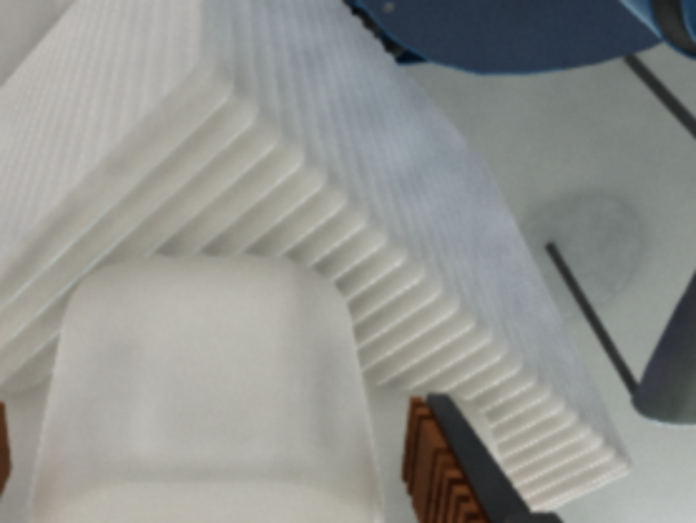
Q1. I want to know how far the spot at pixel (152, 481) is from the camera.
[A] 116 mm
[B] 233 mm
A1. A

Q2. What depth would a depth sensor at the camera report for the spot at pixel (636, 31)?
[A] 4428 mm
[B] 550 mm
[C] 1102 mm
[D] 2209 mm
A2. C

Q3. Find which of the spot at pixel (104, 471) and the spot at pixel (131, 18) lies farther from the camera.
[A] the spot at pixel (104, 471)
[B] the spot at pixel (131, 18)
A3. B

